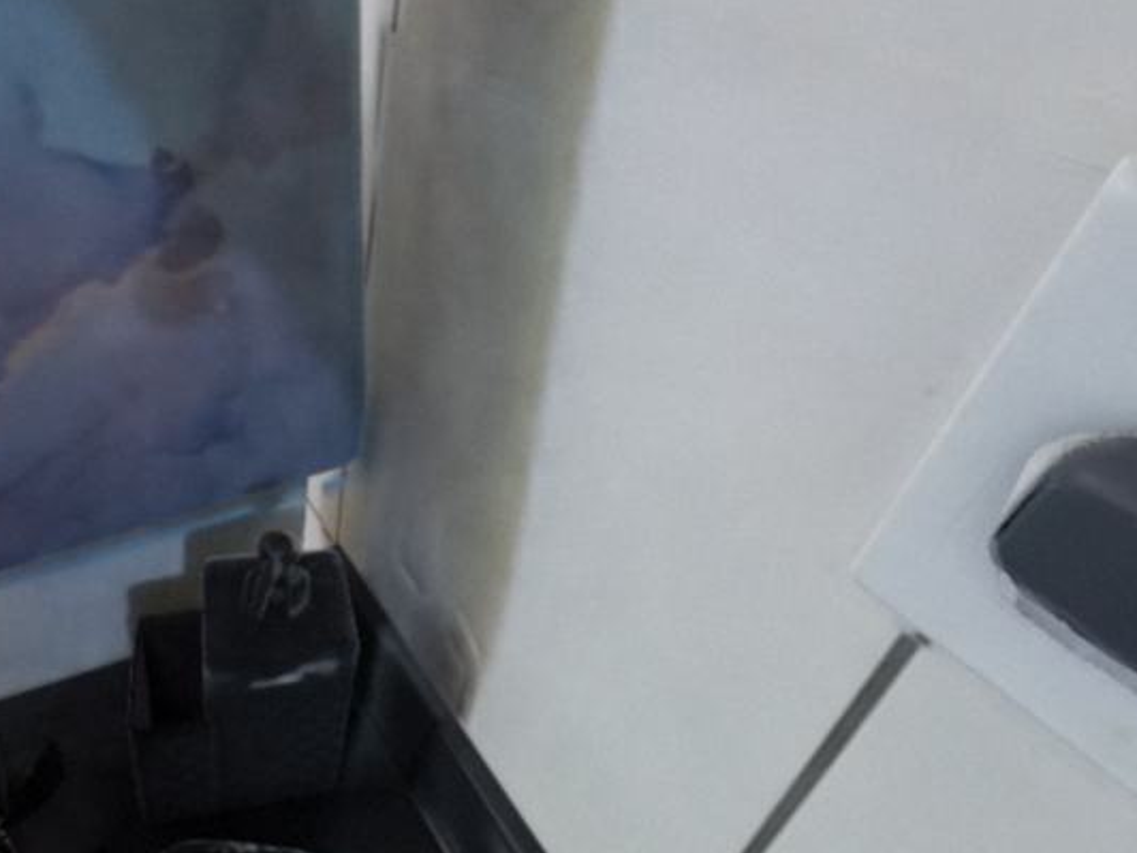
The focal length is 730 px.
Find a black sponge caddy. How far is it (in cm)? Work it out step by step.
Position in the image: (285, 691)
Opposite edges: (130, 696), (354, 668)
Size in the image = √((354 - 130)² + (696 - 668)²) = 226 px
Actual size ≈ 11.7 cm
Depth = focal length · actual size / size in the image = 730 · 11.7 / 226 = 37.8 cm
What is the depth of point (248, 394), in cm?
38.0
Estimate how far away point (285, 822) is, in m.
0.406
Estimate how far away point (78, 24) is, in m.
0.258
